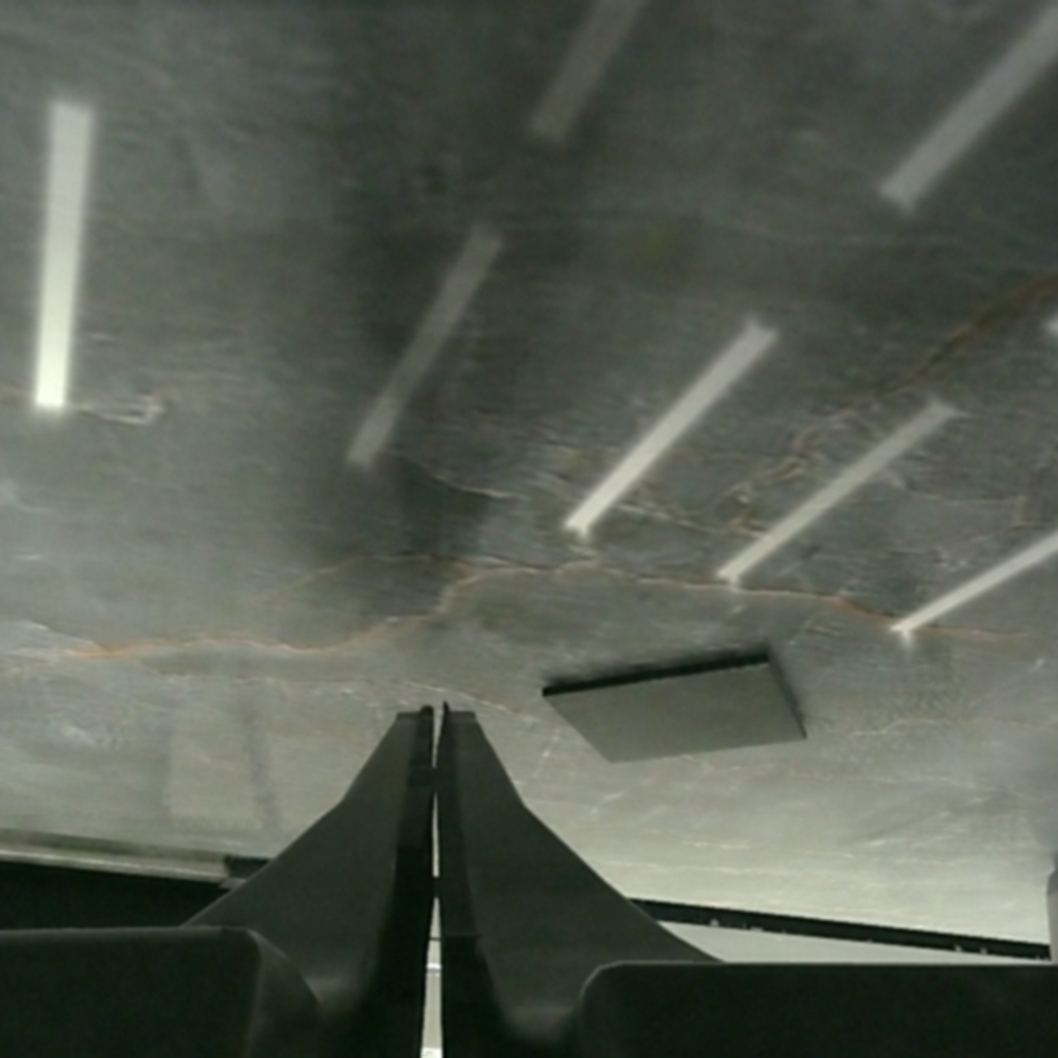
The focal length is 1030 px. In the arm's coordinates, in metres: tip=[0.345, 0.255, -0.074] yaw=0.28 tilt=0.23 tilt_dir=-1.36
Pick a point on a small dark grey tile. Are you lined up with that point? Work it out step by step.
Small dark grey tile: pixel (734, 698)
Going straight down, the gripper lands at: (436, 614)
Offset right in the picture: about 0.047 m
Offset up in the picture: about -0.023 m
Picture right, in the arm's axes = (cos(yaw), sin(yaw)) = (cos(0.28), sin(0.28)) = (0.961, 0.276)
Picture up, in the arm's axes = (-sin(yaw), cos(yaw)) = (-0.276, 0.961)
Move = offset right * picture right + offset up * picture up = 0.047 * (0.961, 0.276) + (-0.023) * (-0.276, 0.961) = (0.052, -0.009) m
Target = tip + move = (0.345, 0.255) + (0.052, -0.009) = (0.397, 0.246) m
Distance to move = sqrt(0.052^2 + (-0.009)^2) = 0.053 m
Lined up (within 0.02 m)? 0.053 >= 0.02, so no
